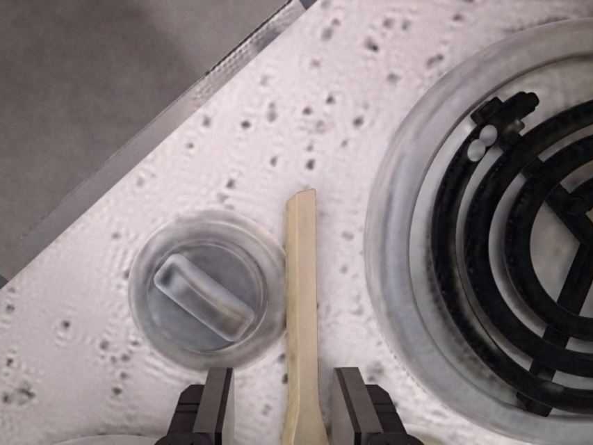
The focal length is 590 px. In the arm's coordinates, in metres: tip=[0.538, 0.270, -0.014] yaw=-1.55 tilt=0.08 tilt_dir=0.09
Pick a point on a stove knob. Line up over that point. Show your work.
Stove knob: at (203, 306)
Where the gripper would land: (281, 367)
Error right in the picture ≈ -0.023 m
Error up in the picture ≈ 0.026 m
Picture right, in the arm's axes = (cos(yaw), sin(yaw)) = (cos(-1.55), sin(-1.55)) = (0.021, -1.000)
Picture up, in the arm's axes = (-sin(yaw), cos(yaw)) = (1.000, 0.021)
Move = error right × picture right + error up × picture up = -0.023 × (0.021, -1.000) + 0.026 × (1.000, 0.021) = (0.026, 0.024) m
Target = tip + move = (0.538, 0.270) + (0.026, 0.024) = (0.564, 0.294) m
Distance to move = √(0.026² + 0.024²) = 0.035 m
Lined up before the move (within 0.02 m)? 0.035 ≥ 0.02, so no
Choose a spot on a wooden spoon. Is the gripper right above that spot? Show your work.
Wooden spoon: at (302, 338)
Where the gripper would land: (281, 367)
Error right in the picture ≈ 0.006 m
Error up in the picture ≈ 0.014 m
Picture right, in the arm's axes = (cos(yaw), sin(yaw)) = (cos(-1.55), sin(-1.55)) = (0.021, -1.000)
Picture up, in the arm's axes = (-sin(yaw), cos(yaw)) = (1.000, 0.021)
Move = error right × picture right + error up × picture up = 0.006 × (0.021, -1.000) + 0.014 × (1.000, 0.021) = (0.014, -0.006) m
Target = tip + move = (0.538, 0.270) + (0.014, -0.006) = (0.552, 0.264) m
Distance to move = √(0.014² + (-0.006)²) = 0.015 m
Lined up (within 0.02 m)? 0.015 < 0.02, so yes
